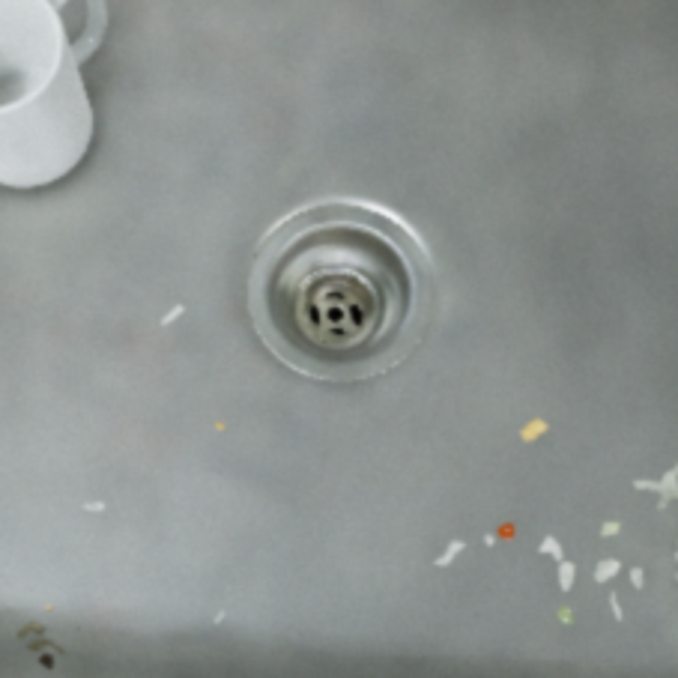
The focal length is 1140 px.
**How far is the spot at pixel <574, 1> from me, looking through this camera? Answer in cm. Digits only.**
74.6

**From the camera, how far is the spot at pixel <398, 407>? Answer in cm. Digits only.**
67.5

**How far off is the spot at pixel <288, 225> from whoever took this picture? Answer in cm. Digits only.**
70.4

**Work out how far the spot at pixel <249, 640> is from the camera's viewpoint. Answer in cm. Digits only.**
62.8

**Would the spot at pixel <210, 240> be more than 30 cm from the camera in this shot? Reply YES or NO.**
YES

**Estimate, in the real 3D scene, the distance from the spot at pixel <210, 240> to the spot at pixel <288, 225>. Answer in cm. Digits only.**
4.9

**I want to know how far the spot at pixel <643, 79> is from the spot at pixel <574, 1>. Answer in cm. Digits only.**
6.7

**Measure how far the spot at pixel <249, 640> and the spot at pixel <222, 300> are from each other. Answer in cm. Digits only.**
20.0

